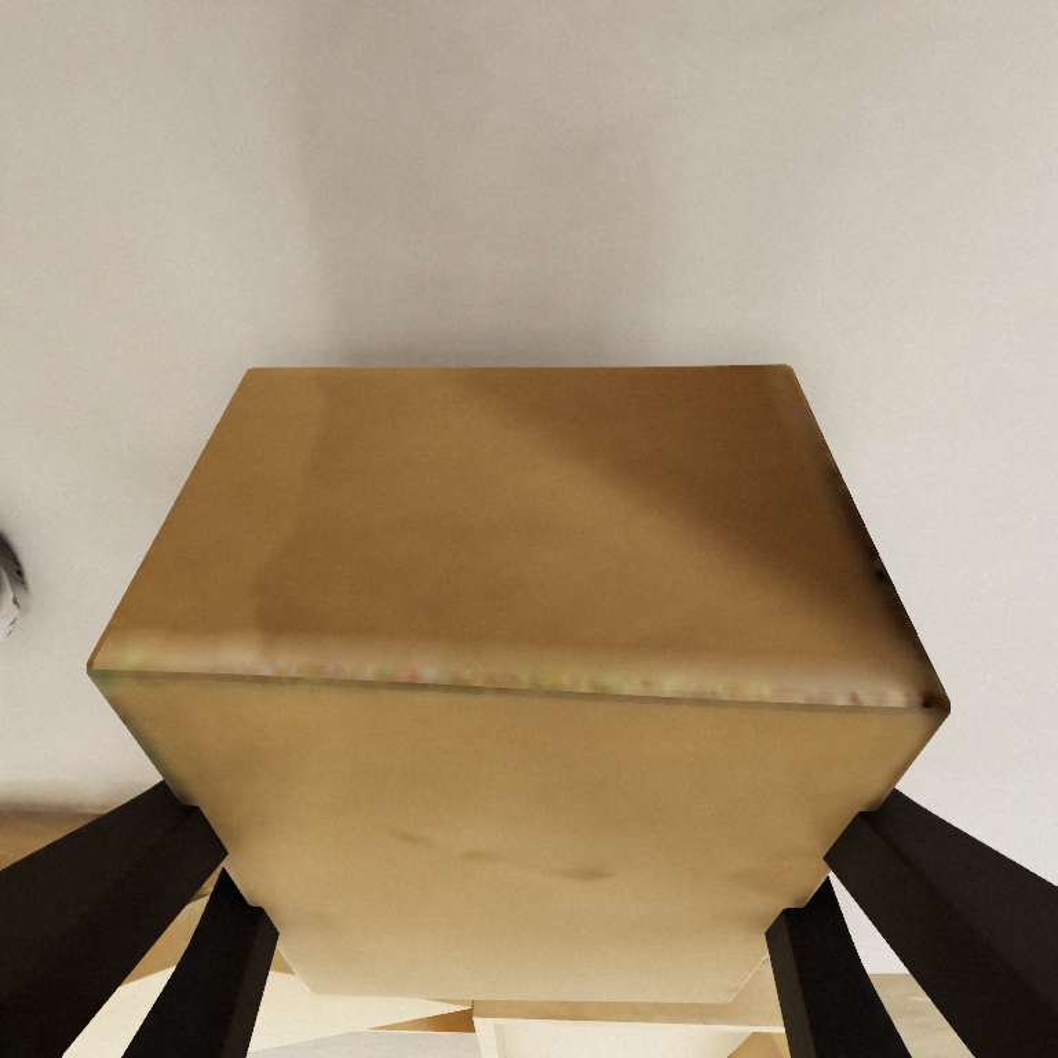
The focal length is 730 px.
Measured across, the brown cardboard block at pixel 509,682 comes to 71 mm.
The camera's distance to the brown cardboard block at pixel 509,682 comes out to 61 mm.
